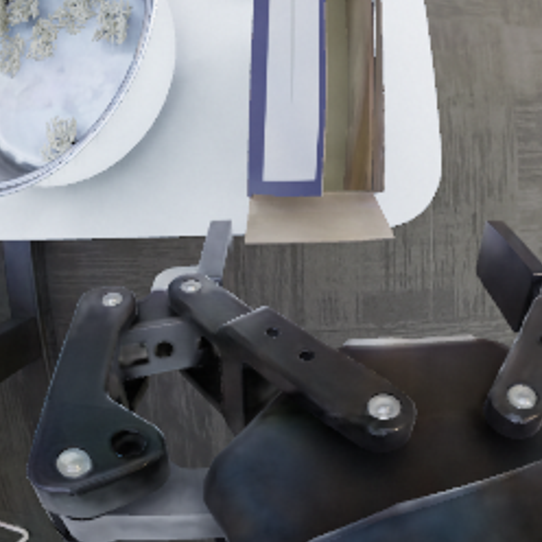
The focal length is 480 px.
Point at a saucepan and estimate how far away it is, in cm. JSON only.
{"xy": [110, 90], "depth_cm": 28.6}
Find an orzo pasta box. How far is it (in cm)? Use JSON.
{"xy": [342, 138], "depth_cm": 22.2}
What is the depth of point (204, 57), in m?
0.292
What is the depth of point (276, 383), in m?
0.083
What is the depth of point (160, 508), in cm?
6.6
